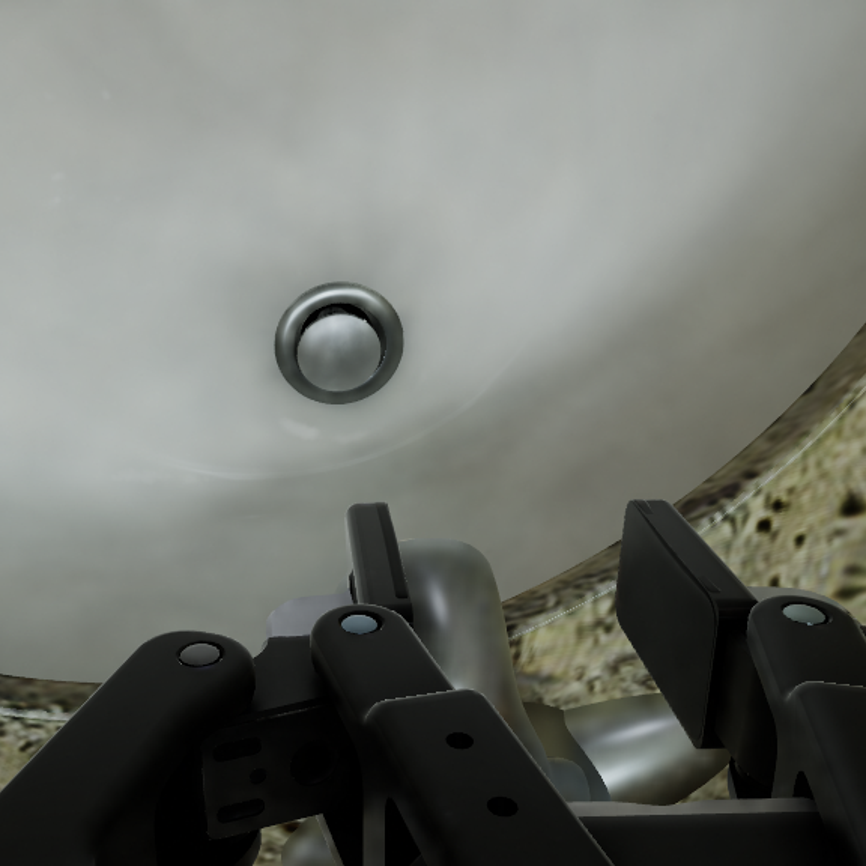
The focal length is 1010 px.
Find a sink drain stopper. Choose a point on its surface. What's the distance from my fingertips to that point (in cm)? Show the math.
Where the fingertips would meet: at (501, 552), depth ≈ 16.6 cm
Sink drain stopper: at (330, 361), depth ≈ 43.1 cm
Ahead = object depth - fingertip depth = 43.1 - 16.6 = 26.5 cm
Right of the fingertips ≈ -1.9 cm
Down from the fingertips ≈ -5.0 cm
Distance = √(ahead² + right² + down²) = √(26.5² + (-1.9)² + (-5.0)²) = 27.0 cm
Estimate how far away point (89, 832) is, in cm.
8.7
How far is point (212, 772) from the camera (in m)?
0.111
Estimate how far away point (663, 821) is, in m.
0.089
